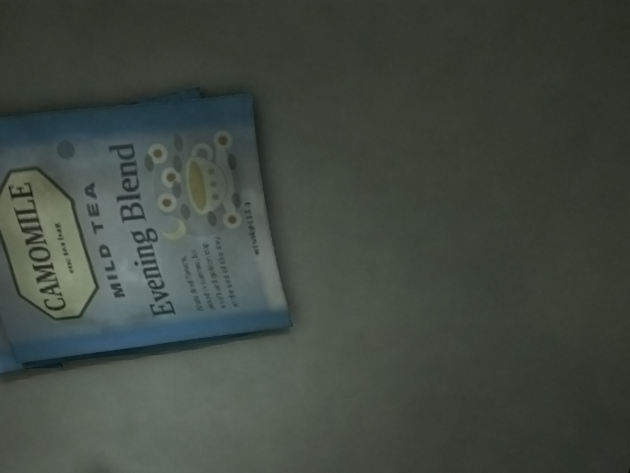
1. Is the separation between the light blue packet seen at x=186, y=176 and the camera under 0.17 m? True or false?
True
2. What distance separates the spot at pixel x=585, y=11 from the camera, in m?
Roughly 0.110 m from the viewpoint.
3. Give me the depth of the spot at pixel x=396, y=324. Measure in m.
About 0.143 m from the camera.
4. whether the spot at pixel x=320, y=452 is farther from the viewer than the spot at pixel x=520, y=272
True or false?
True
